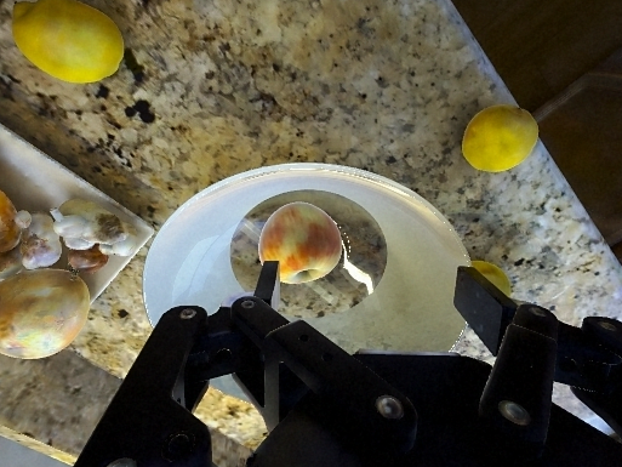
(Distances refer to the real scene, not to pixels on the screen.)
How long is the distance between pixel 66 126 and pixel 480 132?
39.3cm

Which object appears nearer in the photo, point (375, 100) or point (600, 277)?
point (375, 100)

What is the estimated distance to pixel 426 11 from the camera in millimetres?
246

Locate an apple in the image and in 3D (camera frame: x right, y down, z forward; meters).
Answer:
(287, 241), at (-0.019, 0.002, 0.283)

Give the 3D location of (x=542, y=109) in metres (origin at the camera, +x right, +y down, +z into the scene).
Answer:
(0.780, -0.429, 1.004)

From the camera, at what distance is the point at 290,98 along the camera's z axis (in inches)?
11.31

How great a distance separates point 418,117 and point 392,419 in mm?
290

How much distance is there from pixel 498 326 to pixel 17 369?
0.554 meters

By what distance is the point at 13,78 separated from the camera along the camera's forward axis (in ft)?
0.914

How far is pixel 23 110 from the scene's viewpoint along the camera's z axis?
0.970ft

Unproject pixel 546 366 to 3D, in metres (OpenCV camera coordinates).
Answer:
(0.058, 0.031, 0.082)

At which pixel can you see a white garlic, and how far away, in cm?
(92,222), 31.0 cm

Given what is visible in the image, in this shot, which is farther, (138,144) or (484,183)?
(484,183)

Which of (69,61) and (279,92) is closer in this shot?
(69,61)

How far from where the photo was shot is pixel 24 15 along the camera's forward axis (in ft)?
0.675

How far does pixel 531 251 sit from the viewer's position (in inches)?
15.16

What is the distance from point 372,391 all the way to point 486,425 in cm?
2.3

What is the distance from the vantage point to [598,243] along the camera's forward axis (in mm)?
379

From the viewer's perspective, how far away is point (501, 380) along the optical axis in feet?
0.256
